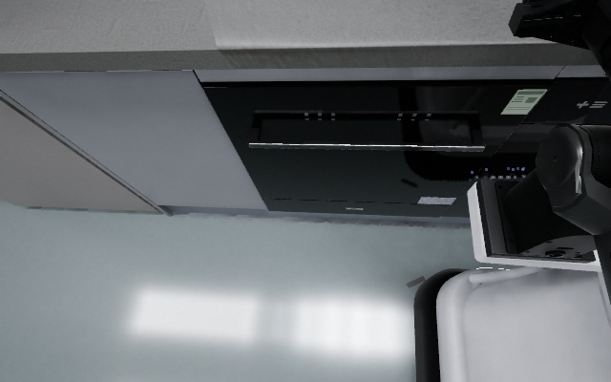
### Estimate how far from the lens the dishwasher door at (423, 163) is. (in millimeters)
748 mm

### Would you say the point at (317, 143) is behind the point at (172, 239), depth-wise, from the camera's view? True or false?
false

### Is the point at (26, 118) at a shallower depth than the point at (431, 28)? True or false?
false

### Find the depth of the point at (538, 226). (in millimeters)
327 mm

### Tell which is farther away: the point at (576, 250) or the point at (108, 239).
the point at (108, 239)

### The point at (172, 239) from the dishwasher door at (423, 163), distance? (in millimeters)
980 mm

